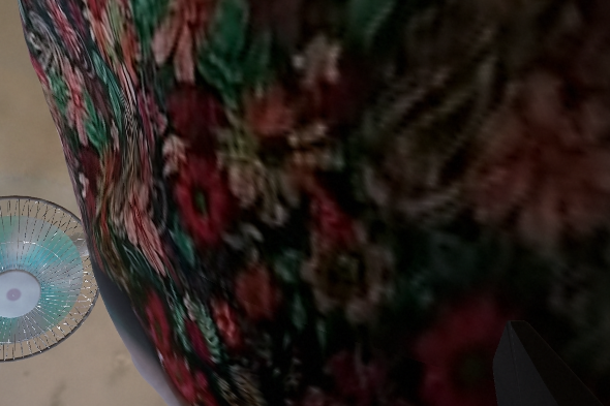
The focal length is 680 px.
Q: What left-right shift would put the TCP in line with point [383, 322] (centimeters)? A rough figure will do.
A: right by 3
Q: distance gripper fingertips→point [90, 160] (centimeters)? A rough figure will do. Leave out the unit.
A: 16
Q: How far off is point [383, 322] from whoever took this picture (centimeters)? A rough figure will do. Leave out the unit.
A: 15
